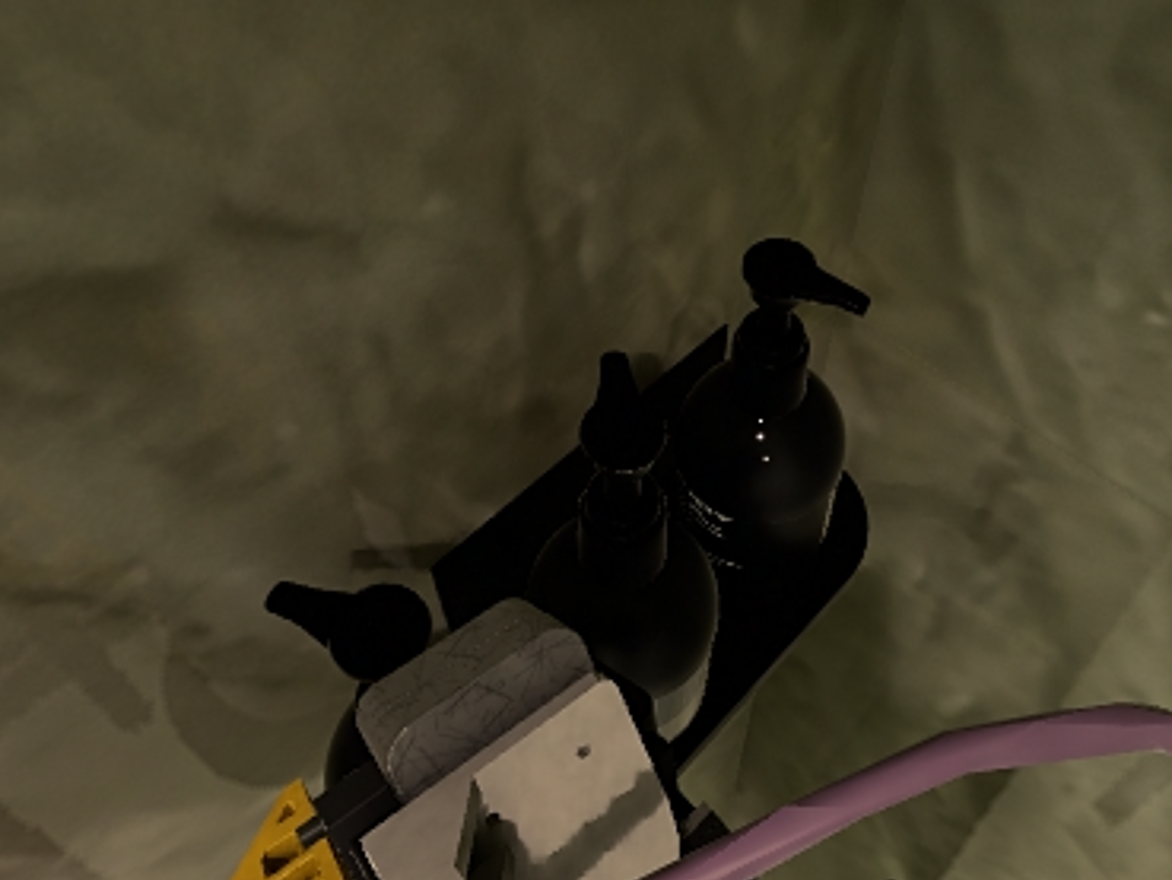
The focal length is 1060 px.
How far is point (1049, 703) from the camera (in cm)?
61.3
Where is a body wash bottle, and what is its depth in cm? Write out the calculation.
Position in the image: (767, 522)
Endpoints: (677, 463), (837, 482)
Size in pixels = sqrt((837 - 677)^2 + (482 - 463)^2) = 161 px
Actual size ≈ 6.2 cm
Depth = focal length * actual size / size in pixels = 1060 * 6.2 / 161 = 40.8 cm
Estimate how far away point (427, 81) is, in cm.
24.4
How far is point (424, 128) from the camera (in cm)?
25.1
